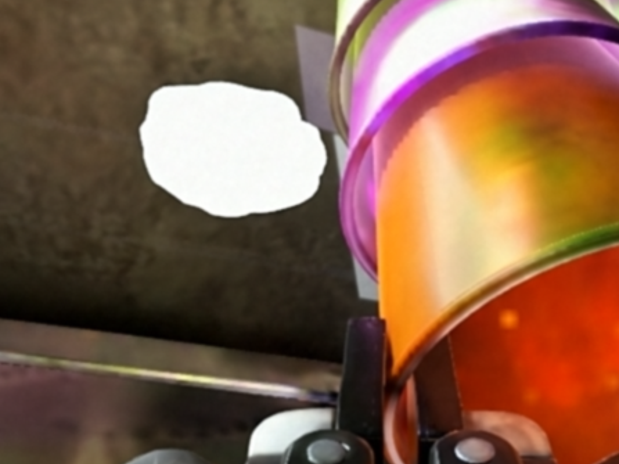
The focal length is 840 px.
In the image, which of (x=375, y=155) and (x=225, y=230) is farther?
(x=225, y=230)

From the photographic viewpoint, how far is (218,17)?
29.8 centimetres

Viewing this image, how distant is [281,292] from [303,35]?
0.140m

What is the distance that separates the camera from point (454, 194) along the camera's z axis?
14.1cm

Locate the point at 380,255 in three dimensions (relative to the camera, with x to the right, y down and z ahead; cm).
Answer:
(1.4, 0.4, 16.4)

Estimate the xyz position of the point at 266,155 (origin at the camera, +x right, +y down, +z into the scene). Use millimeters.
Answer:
(-15, -27, 299)

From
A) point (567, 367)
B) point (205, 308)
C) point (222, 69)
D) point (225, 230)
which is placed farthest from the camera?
point (205, 308)

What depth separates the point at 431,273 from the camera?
0.135m

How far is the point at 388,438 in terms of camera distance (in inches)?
5.68

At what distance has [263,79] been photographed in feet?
1.043

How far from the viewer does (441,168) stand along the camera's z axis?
149 mm

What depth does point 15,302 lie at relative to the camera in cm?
39.3

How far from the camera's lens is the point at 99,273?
384 millimetres

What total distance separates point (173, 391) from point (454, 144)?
0.819ft

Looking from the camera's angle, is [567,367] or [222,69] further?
[222,69]

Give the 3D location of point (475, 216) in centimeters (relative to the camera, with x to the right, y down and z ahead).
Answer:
(2.7, -0.3, 13.3)

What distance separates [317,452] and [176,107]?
0.703 ft

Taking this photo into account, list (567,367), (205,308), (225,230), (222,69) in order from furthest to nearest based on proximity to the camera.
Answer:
(205,308), (225,230), (222,69), (567,367)

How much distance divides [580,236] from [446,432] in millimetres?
33

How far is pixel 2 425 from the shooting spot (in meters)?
0.335

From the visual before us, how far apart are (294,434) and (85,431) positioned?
242 mm

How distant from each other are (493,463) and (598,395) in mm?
84
